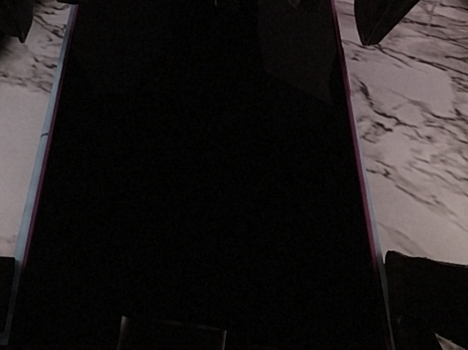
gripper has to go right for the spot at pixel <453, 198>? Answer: Yes
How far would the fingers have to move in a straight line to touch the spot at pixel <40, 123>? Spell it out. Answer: Five inches
